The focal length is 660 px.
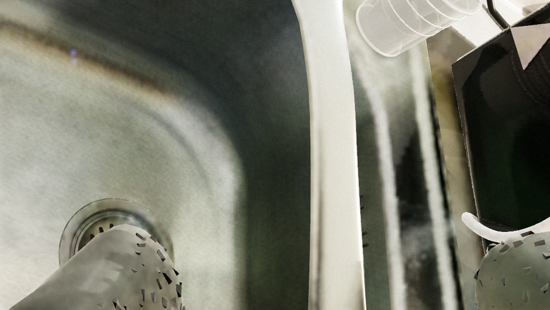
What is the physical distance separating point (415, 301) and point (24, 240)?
0.960ft

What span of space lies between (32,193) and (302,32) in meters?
0.489

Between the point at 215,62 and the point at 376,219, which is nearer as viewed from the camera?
the point at 376,219

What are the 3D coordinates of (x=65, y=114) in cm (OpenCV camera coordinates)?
(-17.8, -3.4, 55.9)

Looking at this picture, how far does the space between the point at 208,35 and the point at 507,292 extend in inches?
19.59

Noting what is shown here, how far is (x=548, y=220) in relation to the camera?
34.8cm

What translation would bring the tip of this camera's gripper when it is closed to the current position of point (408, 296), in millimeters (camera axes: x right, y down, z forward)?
(80, 79, 343)

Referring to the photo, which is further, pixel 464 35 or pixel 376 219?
pixel 464 35

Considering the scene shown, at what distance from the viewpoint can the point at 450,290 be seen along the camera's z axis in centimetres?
45.1

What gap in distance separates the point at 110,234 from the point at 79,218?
48.3 cm

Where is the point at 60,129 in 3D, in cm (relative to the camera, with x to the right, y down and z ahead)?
(-18.1, -2.1, 55.2)

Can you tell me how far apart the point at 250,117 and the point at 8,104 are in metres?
0.203

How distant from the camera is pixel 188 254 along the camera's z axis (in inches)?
22.75

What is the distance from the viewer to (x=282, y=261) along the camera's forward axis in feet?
1.754

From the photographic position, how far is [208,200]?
0.605 meters

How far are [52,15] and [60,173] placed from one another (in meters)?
0.128

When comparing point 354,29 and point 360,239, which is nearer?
point 360,239

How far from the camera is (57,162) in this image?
0.541 metres

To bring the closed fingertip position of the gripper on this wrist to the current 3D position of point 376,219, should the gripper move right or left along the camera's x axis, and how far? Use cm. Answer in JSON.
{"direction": "right", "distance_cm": 6.4}

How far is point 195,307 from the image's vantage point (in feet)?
1.825

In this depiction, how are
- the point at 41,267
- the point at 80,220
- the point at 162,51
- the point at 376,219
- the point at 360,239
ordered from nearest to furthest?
1. the point at 360,239
2. the point at 376,219
3. the point at 41,267
4. the point at 80,220
5. the point at 162,51

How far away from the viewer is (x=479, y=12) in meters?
0.663

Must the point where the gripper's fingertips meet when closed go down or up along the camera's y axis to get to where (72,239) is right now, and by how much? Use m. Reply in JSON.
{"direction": "down", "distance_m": 0.054}

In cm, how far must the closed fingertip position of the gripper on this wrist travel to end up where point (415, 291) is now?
36.8

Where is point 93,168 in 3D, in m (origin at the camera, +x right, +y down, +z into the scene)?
(-0.155, 0.012, 0.558)

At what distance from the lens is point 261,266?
55.6 centimetres

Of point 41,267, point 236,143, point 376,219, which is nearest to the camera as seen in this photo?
point 376,219
